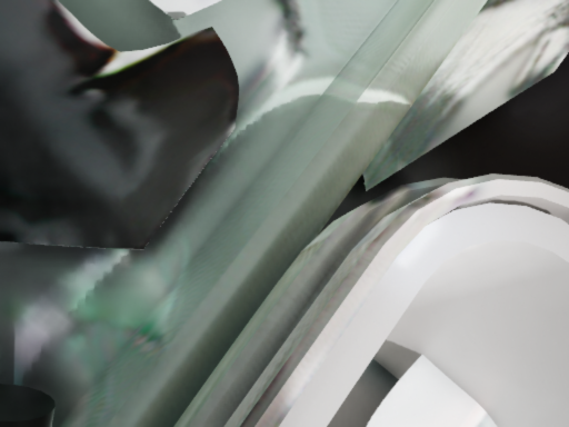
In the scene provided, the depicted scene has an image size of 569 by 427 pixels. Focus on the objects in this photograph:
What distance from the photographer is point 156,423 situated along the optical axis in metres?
0.174

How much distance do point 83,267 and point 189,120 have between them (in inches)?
1.89

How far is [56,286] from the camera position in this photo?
6.93 inches

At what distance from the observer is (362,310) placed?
5.89 inches

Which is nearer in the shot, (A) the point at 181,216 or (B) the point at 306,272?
(B) the point at 306,272

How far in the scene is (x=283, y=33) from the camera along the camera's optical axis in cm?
21.0

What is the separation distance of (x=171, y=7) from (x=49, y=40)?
50 millimetres

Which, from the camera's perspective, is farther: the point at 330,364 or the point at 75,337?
the point at 75,337

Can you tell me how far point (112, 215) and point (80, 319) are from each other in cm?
3.1

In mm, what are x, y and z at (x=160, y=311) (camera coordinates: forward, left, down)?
(180, 33, 26)

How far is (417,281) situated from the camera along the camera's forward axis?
155mm

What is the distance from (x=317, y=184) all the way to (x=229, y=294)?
0.134 feet

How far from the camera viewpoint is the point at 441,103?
0.352 metres

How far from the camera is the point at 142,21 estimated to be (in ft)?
0.651

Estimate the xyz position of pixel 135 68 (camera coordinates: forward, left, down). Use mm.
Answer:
(159, 35, -34)

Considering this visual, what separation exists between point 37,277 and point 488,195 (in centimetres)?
11.6

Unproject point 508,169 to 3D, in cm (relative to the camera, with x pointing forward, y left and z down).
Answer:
(38.1, -12.6, -2.5)

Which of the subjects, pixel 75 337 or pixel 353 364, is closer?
pixel 353 364

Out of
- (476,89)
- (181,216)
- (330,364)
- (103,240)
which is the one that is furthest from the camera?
(476,89)

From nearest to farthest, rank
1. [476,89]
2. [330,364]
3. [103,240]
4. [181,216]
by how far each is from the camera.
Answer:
[330,364], [103,240], [181,216], [476,89]

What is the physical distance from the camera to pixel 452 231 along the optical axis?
0.160 meters

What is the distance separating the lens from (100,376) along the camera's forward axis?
0.570 feet

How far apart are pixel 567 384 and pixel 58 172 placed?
0.553 ft
